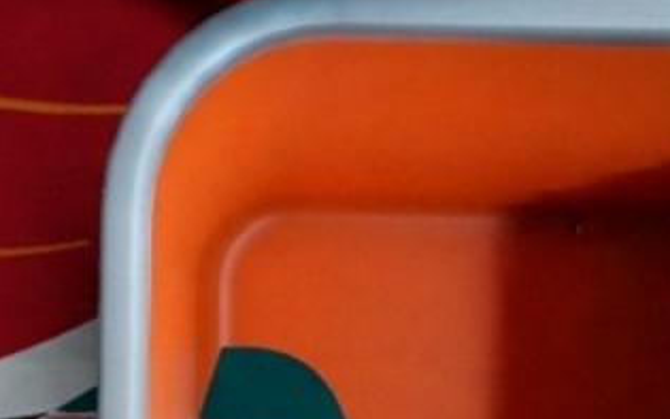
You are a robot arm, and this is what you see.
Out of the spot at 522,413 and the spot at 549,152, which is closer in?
The spot at 549,152.
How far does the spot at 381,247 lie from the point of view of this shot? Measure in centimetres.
33.5 cm.
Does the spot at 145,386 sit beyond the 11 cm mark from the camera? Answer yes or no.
Yes.
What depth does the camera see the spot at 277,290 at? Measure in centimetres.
33.1 cm.
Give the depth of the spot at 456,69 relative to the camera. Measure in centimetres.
22.2 cm.
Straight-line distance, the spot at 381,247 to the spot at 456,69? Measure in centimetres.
11.8 cm.
